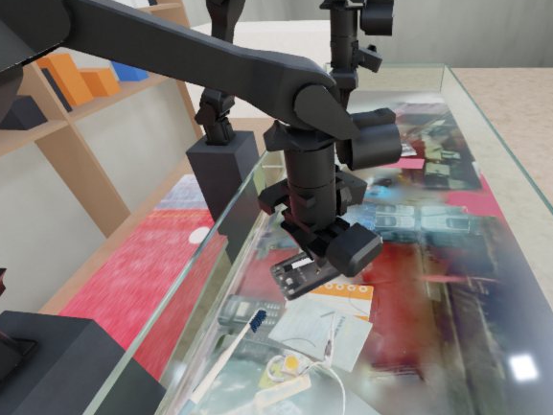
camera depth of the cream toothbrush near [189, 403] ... 34.3 cm
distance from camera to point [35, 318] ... 50.6 cm
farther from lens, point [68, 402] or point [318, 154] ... Point [68, 402]
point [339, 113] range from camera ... 25.0 cm
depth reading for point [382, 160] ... 29.9 cm
